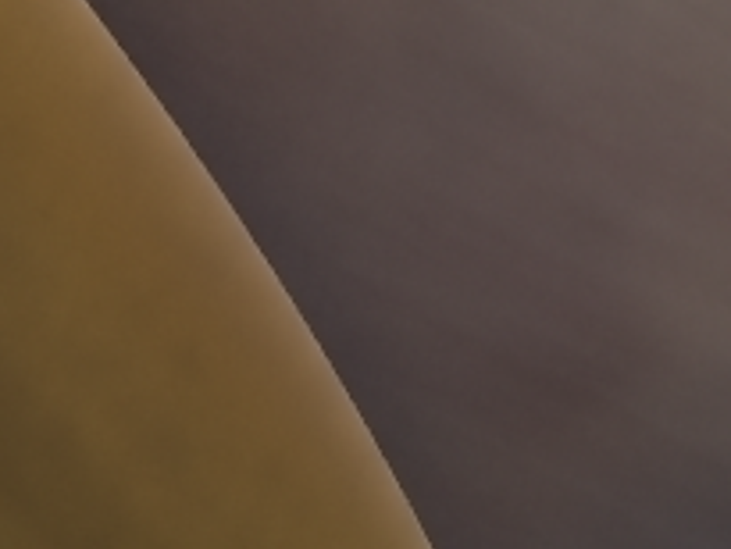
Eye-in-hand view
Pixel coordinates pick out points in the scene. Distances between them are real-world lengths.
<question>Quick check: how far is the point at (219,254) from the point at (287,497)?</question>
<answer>0.3 inches.</answer>
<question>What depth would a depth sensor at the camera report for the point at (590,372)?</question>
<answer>3.1 inches.</answer>
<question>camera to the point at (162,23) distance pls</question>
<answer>2.8 inches.</answer>
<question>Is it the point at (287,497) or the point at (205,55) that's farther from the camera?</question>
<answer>The point at (205,55).</answer>
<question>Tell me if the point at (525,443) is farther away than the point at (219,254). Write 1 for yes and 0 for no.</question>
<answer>1</answer>
